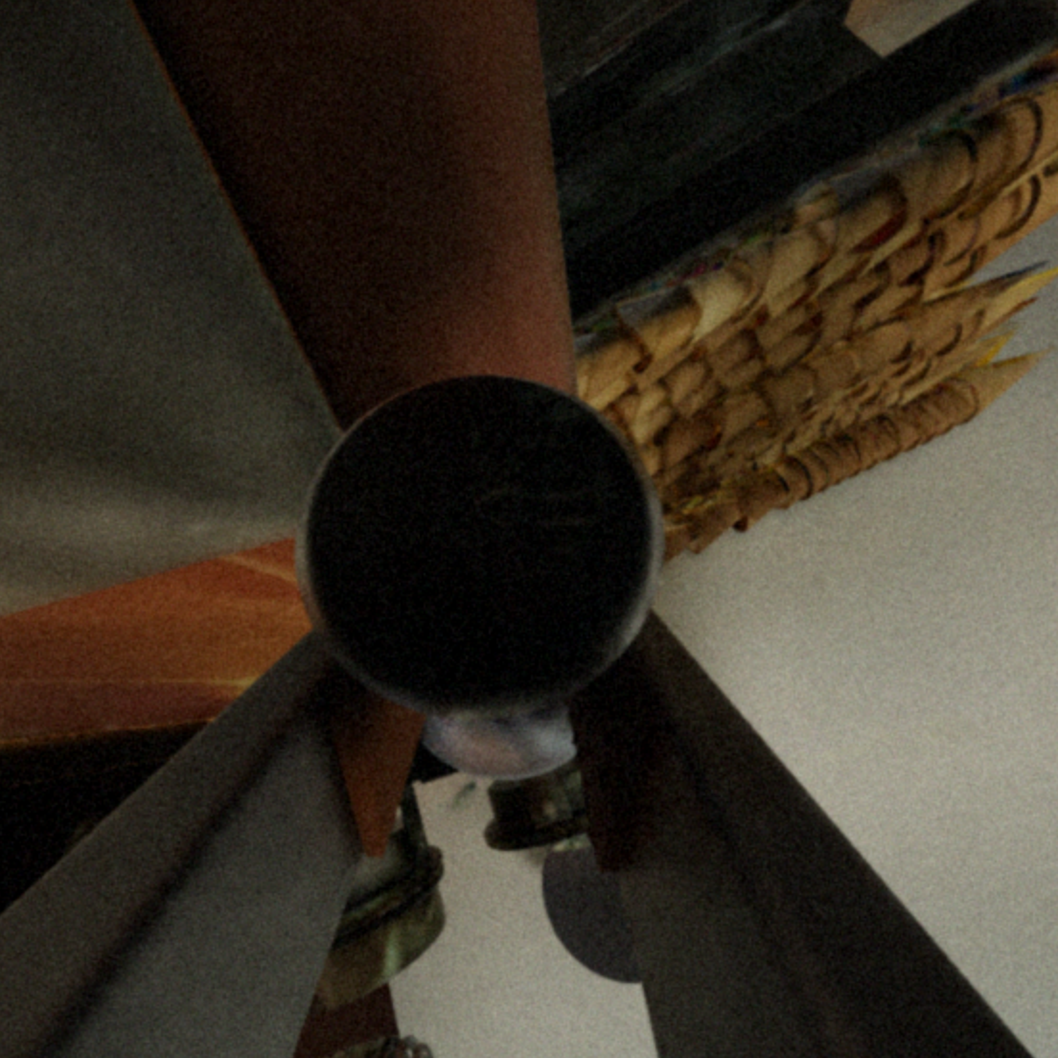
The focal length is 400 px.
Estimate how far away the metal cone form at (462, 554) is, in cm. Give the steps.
Actual span ≈ 2.2 cm
Opposite edges: (312, 476), (630, 642)
Apparent span = √((630 − 312)² + (642 − 476)²) = 359 px
Depth = focal length × actual span ÷ apparent span = 400 × 2.2 ÷ 359 = 2.5 cm
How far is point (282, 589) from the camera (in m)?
0.14
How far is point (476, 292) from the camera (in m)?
0.07
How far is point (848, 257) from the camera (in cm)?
38.7
